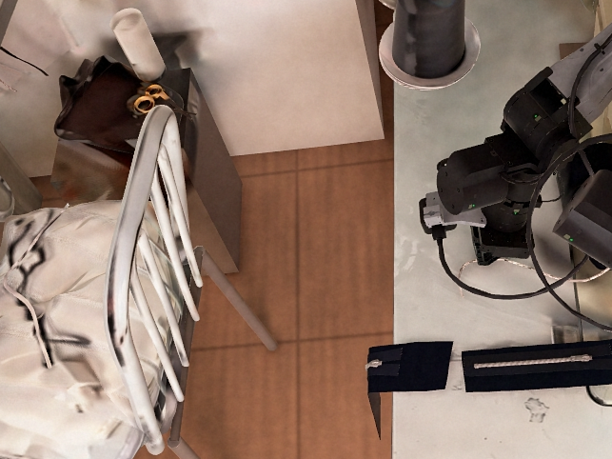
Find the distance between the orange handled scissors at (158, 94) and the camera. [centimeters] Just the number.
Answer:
184.5
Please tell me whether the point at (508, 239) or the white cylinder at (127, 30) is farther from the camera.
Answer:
white cylinder at (127, 30)
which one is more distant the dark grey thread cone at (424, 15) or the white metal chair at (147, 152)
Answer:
white metal chair
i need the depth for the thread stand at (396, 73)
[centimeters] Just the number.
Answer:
111.7
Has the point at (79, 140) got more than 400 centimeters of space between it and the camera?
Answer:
No
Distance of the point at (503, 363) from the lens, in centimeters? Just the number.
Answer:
104.8
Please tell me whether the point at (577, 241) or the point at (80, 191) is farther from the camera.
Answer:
point at (80, 191)
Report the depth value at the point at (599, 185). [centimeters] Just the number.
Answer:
67.7
